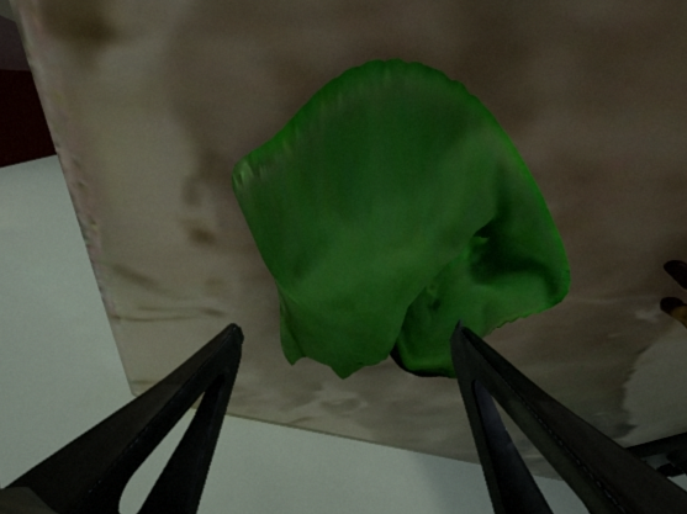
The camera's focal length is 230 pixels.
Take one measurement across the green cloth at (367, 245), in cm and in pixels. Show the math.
Real size ≈ 12.4 cm
Edge pixels: (280, 304), (515, 147)
Size in the image = √((515 − 280)² + (304 − 147)²) = 283 px
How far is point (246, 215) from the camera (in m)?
0.11
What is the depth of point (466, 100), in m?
0.07
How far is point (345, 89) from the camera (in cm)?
7.7
